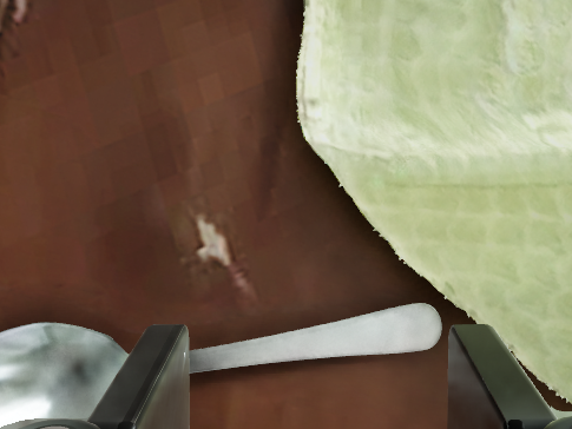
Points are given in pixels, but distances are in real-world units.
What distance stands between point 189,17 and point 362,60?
0.051 meters

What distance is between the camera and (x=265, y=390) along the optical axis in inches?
9.04

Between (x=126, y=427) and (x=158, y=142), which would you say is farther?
(x=158, y=142)

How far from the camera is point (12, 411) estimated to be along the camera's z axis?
0.208 m

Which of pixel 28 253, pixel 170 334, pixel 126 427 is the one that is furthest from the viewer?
pixel 28 253

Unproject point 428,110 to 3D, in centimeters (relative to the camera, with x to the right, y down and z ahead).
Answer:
(4.0, -3.0, 23.3)

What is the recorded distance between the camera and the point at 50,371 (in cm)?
21.5

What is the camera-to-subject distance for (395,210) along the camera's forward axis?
227 mm

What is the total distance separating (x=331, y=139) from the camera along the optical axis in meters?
0.228

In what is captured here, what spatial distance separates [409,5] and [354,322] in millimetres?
92

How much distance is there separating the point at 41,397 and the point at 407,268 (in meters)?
0.105

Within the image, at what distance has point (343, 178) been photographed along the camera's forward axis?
226 mm

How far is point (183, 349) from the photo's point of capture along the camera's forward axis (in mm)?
126

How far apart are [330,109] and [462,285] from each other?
61 millimetres

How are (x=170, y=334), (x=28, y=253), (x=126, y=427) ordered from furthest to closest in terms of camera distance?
(x=28, y=253)
(x=170, y=334)
(x=126, y=427)

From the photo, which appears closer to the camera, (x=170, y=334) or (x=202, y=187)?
(x=170, y=334)

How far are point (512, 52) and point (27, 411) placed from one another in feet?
0.524

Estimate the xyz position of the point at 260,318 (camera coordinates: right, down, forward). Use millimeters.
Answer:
(-7, 29, 230)

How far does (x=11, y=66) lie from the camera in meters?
0.220

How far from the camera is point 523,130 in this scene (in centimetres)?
22.5

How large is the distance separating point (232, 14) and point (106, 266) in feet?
0.257

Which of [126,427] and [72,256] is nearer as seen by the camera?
[126,427]

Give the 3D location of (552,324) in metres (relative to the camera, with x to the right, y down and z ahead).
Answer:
(0.072, 0.030, 0.222)
